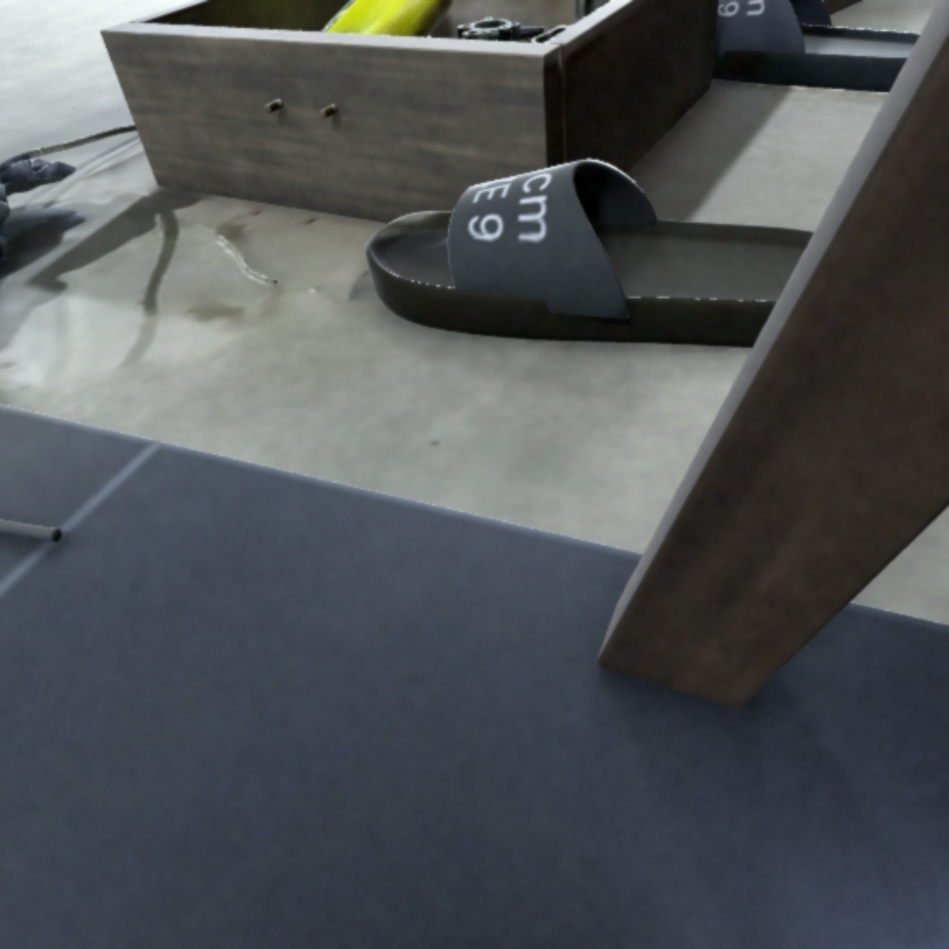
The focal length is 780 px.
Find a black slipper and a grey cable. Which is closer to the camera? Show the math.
Black slipper: pixel (562, 262), depth ≈ 37.3 cm
Grey cable: pixel (15, 529), depth ≈ 30.1 cm
Comparison: 30.1 < 37.3
Closer to the camera: grey cable
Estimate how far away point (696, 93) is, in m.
0.65
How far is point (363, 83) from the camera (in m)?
0.47
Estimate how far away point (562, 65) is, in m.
0.43
